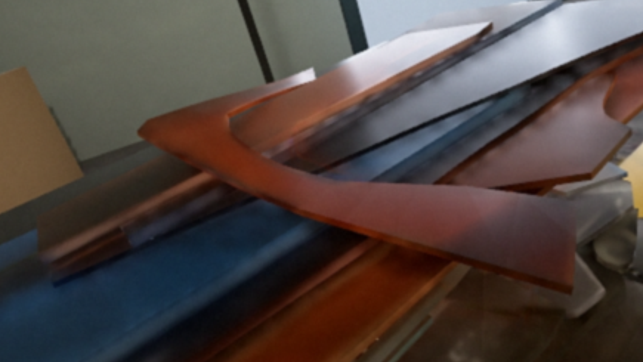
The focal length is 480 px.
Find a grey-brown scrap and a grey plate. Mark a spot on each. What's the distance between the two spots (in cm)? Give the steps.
Grey-brown scrap: pixel (624, 232), depth ≈ 32.0 cm
Grey plate: pixel (512, 22), depth ≈ 33.2 cm
Difference across the image ≈ 15.8 cm
Depth difference = 33.2 - 32.0 = 1.2 cm
Total distance = √(difference across the image² + depth difference²) = √(15.8² + 1.2²) = 15.8 cm
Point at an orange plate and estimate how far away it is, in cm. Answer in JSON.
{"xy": [398, 61], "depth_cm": 30.8}
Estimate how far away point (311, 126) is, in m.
0.252
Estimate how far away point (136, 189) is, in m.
0.230
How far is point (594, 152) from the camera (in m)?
0.180
